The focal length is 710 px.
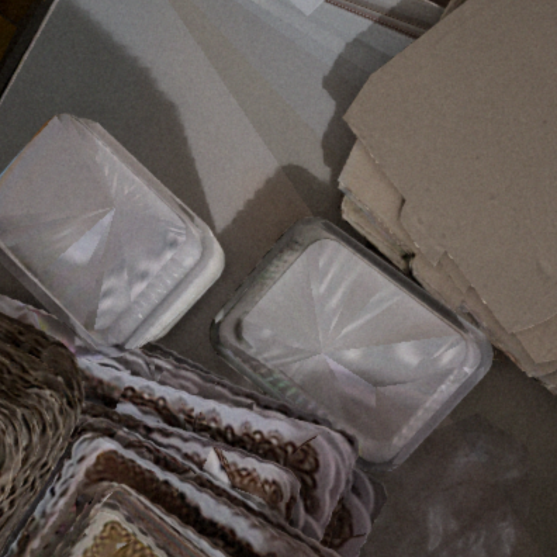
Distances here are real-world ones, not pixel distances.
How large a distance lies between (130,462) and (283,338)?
14.5cm

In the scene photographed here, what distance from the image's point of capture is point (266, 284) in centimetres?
54.5

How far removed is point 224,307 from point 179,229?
14.2 centimetres

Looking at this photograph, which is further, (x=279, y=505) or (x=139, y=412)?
(x=139, y=412)

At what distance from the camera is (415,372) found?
514 millimetres

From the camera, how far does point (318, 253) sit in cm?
53.1

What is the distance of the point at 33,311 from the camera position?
1.718ft

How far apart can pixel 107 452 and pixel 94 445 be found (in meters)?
0.010

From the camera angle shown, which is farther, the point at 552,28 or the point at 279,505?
the point at 552,28

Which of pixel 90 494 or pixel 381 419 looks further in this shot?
pixel 381 419

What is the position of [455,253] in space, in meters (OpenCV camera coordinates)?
(0.132, -0.018, 0.553)

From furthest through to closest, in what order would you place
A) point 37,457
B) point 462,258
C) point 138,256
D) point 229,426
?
point 462,258 > point 229,426 > point 138,256 > point 37,457

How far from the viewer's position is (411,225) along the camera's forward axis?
0.560m

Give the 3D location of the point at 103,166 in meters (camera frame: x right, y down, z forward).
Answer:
(-0.113, -0.072, 0.459)

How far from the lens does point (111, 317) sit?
0.450 meters

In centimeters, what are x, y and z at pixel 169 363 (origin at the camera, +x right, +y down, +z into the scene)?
(-8.1, 6.3, 52.1)

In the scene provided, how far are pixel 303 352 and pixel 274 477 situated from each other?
3.90 inches

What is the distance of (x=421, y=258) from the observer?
56.2 cm

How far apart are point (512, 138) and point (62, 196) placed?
1.083ft

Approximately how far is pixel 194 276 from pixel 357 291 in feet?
0.402

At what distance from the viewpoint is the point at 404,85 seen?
0.569 m

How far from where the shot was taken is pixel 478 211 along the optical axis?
21.77 inches

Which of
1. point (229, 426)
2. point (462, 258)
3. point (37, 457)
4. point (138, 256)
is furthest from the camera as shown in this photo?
point (462, 258)
